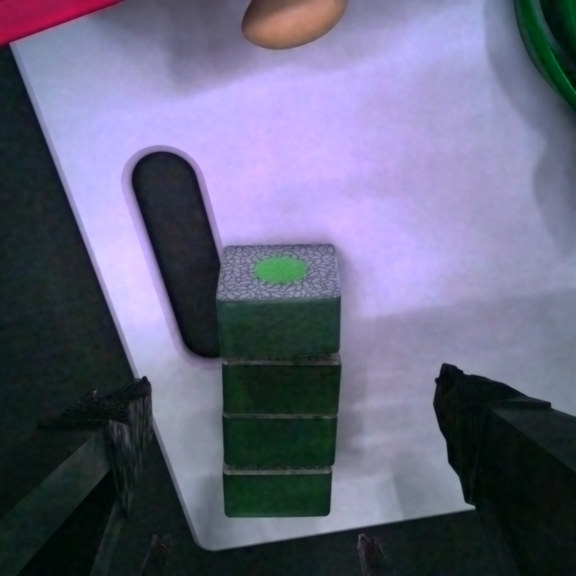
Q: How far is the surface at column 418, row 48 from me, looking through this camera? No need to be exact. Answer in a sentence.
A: The distance between the lens and the surface at column 418, row 48 is 8 in.
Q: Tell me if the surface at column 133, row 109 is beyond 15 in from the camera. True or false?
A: False.
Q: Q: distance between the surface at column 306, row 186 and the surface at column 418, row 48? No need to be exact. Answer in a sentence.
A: Measured in 3D, the distance from the surface at column 306, row 186 to the surface at column 418, row 48 is 2 in.
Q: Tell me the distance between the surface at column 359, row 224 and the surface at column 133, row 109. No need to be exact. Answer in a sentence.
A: The 3D distance between the surface at column 359, row 224 and the surface at column 133, row 109 comes to 3 in.
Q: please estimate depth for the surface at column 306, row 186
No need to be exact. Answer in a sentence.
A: The surface at column 306, row 186 sits 8 in from the camera.
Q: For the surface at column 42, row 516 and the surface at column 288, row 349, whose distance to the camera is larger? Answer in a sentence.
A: Between the surface at column 42, row 516 and the surface at column 288, row 349, the greater distance from the camera belongs to the surface at column 288, row 349.
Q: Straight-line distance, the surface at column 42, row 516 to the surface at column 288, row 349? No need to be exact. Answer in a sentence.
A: As the crow flies, the surface at column 42, row 516 to the surface at column 288, row 349 is 4 in.
